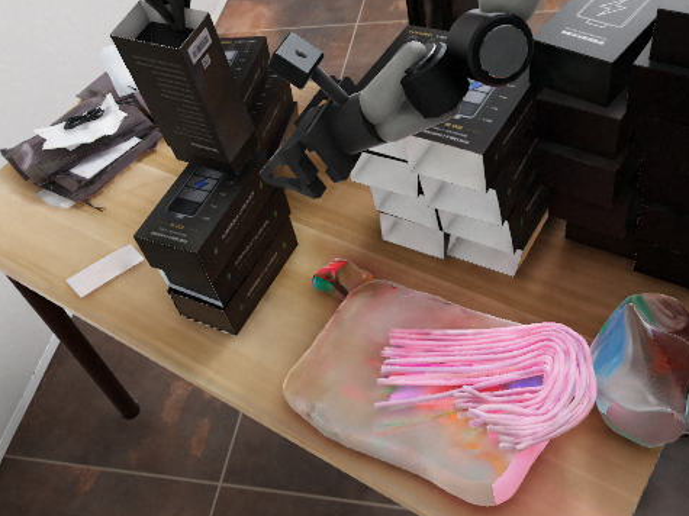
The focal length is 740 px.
Input: Which is the closer of the two, the black printed box at pixel <199, 123> or the spot at pixel <283, 505>?
Output: the black printed box at pixel <199, 123>
Input: Determine whether the spot at pixel <289, 193> or the spot at pixel <234, 363> is closer to the camera.
Output: the spot at pixel <234, 363>
Input: The spot at pixel <166, 206> is how far from the camera in inches?
Output: 37.1 in
Input: What depth does the camera see the spot at pixel <389, 455> at in inches?
Output: 33.3 in
Input: depth of the spot at pixel <596, 202>
In inches, please.
Output: 35.6 in
